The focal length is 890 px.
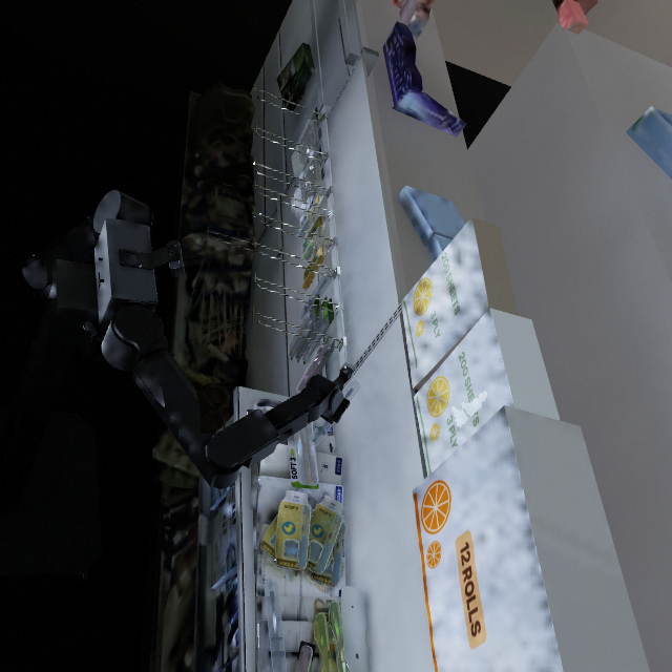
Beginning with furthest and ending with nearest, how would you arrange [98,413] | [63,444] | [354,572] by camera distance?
[98,413] > [63,444] > [354,572]

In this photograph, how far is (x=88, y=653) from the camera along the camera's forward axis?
2.92 metres

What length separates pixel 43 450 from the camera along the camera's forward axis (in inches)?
118.70

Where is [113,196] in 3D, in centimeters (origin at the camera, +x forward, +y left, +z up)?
(229.0, 57.1, 35.7)

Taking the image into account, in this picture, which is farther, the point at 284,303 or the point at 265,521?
the point at 284,303

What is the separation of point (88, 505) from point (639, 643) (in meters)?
1.98

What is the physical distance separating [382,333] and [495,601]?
3.099 feet

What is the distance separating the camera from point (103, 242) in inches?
86.77

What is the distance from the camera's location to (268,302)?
3.42 meters

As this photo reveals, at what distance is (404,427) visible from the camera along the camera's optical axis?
7.008 ft

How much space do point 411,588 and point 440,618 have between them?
22.8cm

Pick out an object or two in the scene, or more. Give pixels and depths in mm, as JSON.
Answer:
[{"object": "blue angular box", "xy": [428, 208], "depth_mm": 2647}, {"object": "yellow toothbrush pack", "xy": [288, 558], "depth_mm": 2129}, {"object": "orange fruit tissue pack", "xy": [553, 578], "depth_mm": 1499}]

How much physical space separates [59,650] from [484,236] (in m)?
1.95

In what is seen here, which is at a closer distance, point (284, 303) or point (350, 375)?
point (350, 375)

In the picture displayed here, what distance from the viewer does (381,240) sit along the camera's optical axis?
8.313ft

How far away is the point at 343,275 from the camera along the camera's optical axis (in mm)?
2744

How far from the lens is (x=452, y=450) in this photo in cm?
192.0

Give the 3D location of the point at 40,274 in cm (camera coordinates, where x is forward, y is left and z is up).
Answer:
(249.9, 82.9, 17.2)
